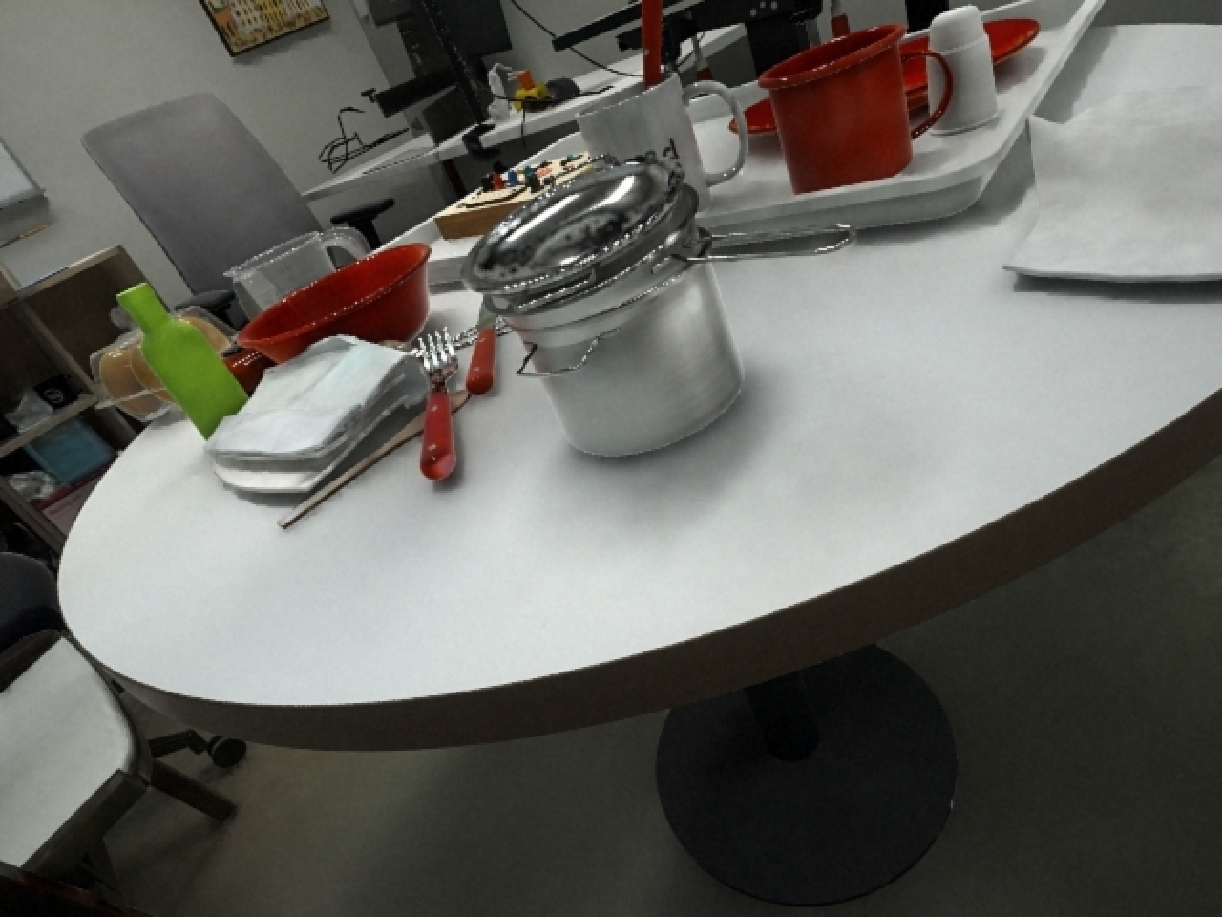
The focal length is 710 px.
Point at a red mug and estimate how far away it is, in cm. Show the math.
Location: (852, 132)
Edge pixels: (779, 134), (952, 79)
Size in the image = √((952 - 779)² + (134 - 79)²) = 182 px
Physical size ≈ 11.2 cm
Distance = focal length · physical size / size in the image = 710 · 11.2 / 182 = 43.7 cm
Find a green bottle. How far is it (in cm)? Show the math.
Location: (209, 392)
Edge pixels: (154, 373), (203, 336)
Size in the image = √((203 - 154)² + (373 - 336)²) = 61 px
Physical size ≈ 4.0 cm
Distance = focal length · physical size / size in the image = 710 · 4.0 / 61 = 46.6 cm
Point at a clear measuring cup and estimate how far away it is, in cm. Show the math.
Location: (289, 276)
Edge pixels: (247, 290), (358, 232)
Size in the image = √((358 - 247)² + (290 - 232)²) = 125 px
Physical size ≈ 10.8 cm
Distance = focal length · physical size / size in the image = 710 · 10.8 / 125 = 61.3 cm
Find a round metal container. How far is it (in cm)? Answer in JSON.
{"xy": [632, 281], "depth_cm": 26.3}
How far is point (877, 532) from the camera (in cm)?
22.0
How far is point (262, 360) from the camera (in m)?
0.562
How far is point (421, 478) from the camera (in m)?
0.363
